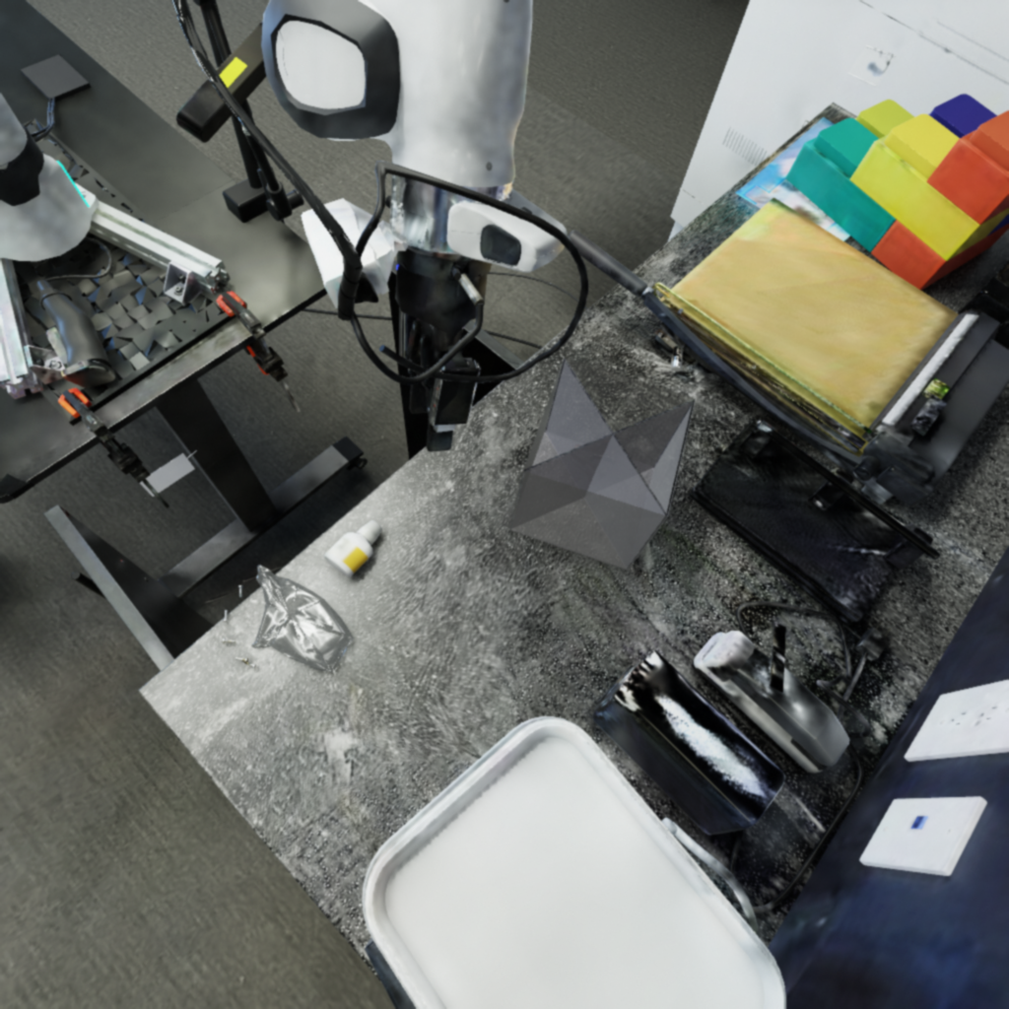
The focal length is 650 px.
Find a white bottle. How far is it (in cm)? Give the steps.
Position in the image: (345, 553)
Edge pixels: (334, 568), (364, 538)
Size in pixels = √((364 - 334)² + (568 - 538)²) = 42 px
Actual size ≈ 4.8 cm
Depth = focal length · actual size / size in pixels = 650 · 4.8 / 42 = 74.3 cm
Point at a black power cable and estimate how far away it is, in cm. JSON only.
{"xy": [867, 643], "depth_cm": 74.0}
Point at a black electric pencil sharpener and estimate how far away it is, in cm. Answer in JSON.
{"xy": [670, 741], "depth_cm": 60.1}
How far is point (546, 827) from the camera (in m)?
0.433
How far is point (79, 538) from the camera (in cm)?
78.5
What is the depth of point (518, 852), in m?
0.426
